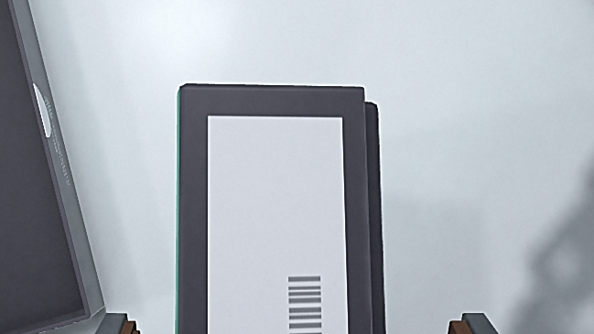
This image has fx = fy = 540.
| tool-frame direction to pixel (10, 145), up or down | down |
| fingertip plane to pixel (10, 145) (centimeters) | 17 |
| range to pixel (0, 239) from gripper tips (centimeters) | 22 |
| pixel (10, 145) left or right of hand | left |
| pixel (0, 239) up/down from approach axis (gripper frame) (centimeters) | down: 6 |
